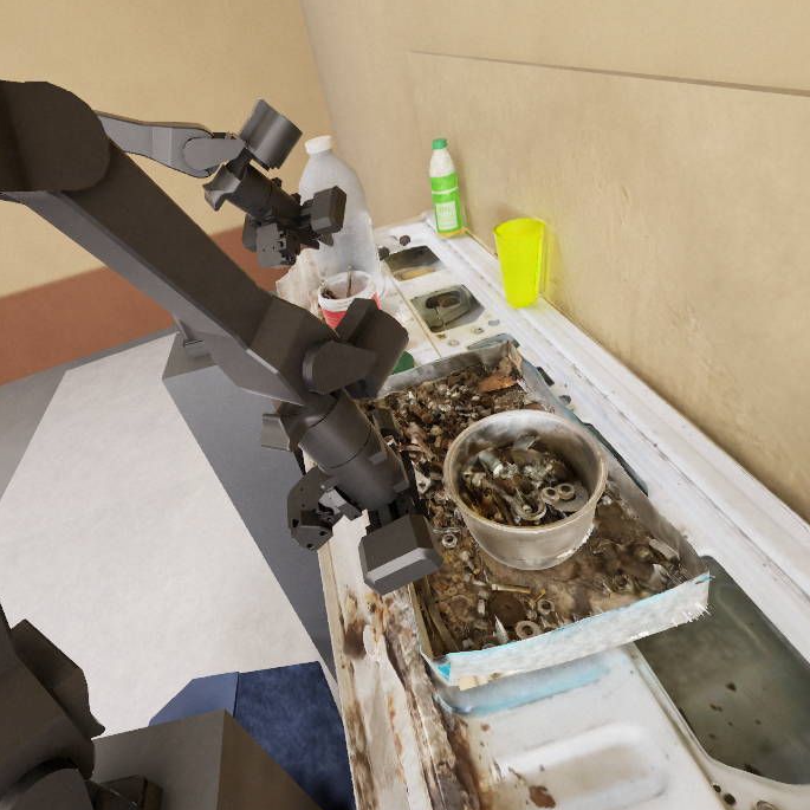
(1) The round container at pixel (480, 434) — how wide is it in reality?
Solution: Approximately 13.4 cm.
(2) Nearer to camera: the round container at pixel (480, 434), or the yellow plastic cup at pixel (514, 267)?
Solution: Going with the round container.
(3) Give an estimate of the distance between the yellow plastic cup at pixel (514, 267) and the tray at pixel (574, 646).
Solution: It comes to 56.3 cm.
